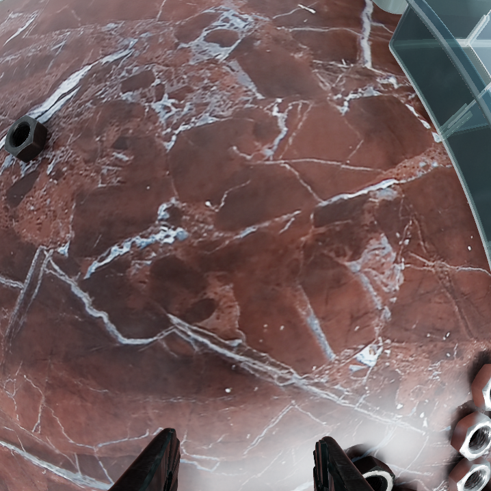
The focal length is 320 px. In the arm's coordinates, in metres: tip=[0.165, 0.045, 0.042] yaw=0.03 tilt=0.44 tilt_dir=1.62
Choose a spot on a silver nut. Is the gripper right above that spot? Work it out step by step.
Silver nut: pixel (484, 399)
Where the gripper would land: (251, 403)
Offset right in the image ~ 0.116 m
Offset up in the image ~ -0.002 m
Image right, in the arm's axes = (cos(yaw), sin(yaw)) = (cos(0.03), sin(0.03)) = (1.000, 0.030)
Image up, in the arm's axes = (-sin(yaw), cos(yaw)) = (-0.030, 1.000)
Move = offset right * image right + offset up * image up = 0.116 * (1.000, 0.030) + (-0.002) * (-0.030, 1.000) = (0.116, 0.001) m
Target = tip + move = (0.165, 0.045) + (0.116, 0.001) = (0.281, 0.046) m
Distance to move = sqrt(0.116**2 + 0.001**2) = 0.116 m
Lined up (within 0.02 m)? 0.116 >= 0.02, so no
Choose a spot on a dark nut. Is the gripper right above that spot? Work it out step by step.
Dark nut: pixel (15, 143)
Where the gripper would land: (251, 403)
Offset right in the image ~ -0.141 m
Offset up in the image ~ 0.124 m
Image right, in the arm's axes = (cos(yaw), sin(yaw)) = (cos(0.03), sin(0.03)) = (1.000, 0.030)
Image up, in the arm's axes = (-sin(yaw), cos(yaw)) = (-0.030, 1.000)
Move = offset right * image right + offset up * image up = -0.141 * (1.000, 0.030) + 0.124 * (-0.030, 1.000) = (-0.145, 0.120) m
Target = tip + move = (0.165, 0.045) + (-0.145, 0.120) = (0.020, 0.165) m
Distance to move = sqrt((-0.145)**2 + 0.120**2) = 0.188 m
Lined up (within 0.02 m)? 0.188 >= 0.02, so no
